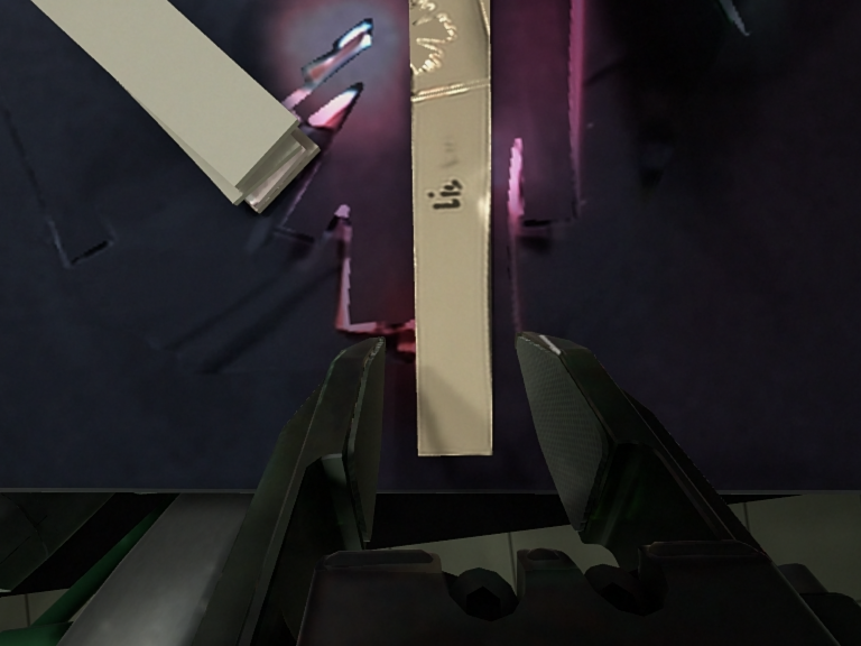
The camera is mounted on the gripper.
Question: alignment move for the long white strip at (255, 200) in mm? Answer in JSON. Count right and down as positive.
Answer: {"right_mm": -68, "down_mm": -36}

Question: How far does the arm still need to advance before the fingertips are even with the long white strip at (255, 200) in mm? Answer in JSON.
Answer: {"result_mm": 40}

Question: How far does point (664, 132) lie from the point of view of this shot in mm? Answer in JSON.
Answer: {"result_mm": 130}

